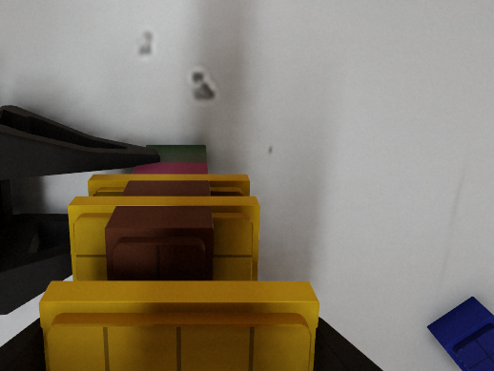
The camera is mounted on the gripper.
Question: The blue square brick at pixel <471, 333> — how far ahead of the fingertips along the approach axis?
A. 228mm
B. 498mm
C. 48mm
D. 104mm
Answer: D

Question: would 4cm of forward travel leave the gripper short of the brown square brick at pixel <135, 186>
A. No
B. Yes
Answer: B

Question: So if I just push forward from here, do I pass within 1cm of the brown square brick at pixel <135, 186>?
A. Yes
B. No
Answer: B

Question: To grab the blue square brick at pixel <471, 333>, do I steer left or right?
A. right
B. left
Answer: A

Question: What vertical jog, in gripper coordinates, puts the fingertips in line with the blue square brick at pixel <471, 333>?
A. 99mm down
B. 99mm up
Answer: A

